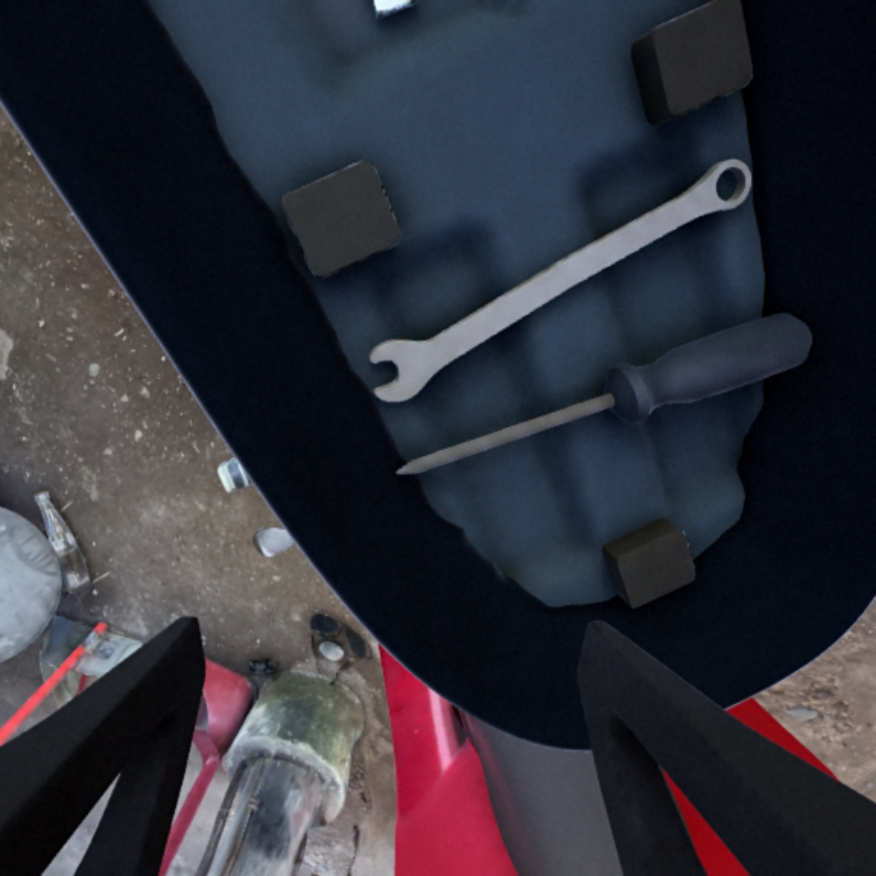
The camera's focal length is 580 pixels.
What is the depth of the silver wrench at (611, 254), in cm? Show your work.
Actual size ≈ 13.7 cm
Endpoints: (397, 369), (751, 180)
Apparent size = √((751 − 397)² + (369 − 180)²) = 401 px
Distance = focal length × actual size ÷ apparent size = 580 × 13.7 ÷ 401 = 19.8 cm
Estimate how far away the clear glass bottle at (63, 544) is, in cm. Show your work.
Actual size ≈ 23.4 cm
Endpoints: (45, 491), (80, 589)
Apparent size = √((80 − 45)² + (589 − 491)²) = 104 px
Distance = focal length × actual size ÷ apparent size = 580 × 23.4 ÷ 104 = 130.5 cm
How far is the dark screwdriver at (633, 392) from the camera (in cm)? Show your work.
Actual size ≈ 14.8 cm
Endpoints: (396, 470), (810, 334)
Apparent size = √((810 − 396)² + (470 − 334)²) = 436 px
Distance = focal length × actual size ÷ apparent size = 580 × 14.8 ÷ 436 = 19.7 cm
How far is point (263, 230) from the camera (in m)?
0.18
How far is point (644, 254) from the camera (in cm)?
21.2
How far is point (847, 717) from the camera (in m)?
1.02
